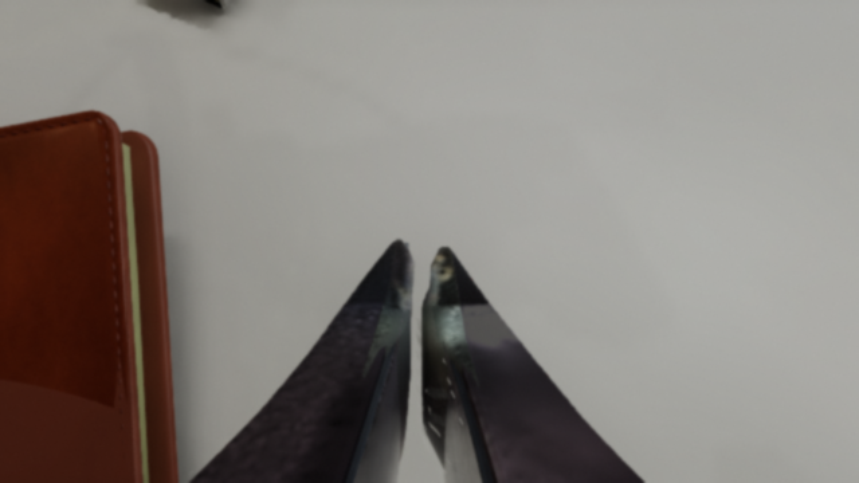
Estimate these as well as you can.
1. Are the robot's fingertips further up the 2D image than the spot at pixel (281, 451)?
yes
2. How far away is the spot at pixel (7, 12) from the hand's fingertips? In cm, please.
25.0 centimetres
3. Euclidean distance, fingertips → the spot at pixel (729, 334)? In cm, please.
13.5 centimetres
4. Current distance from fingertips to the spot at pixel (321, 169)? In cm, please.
12.2 centimetres
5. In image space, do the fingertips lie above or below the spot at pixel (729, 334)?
above
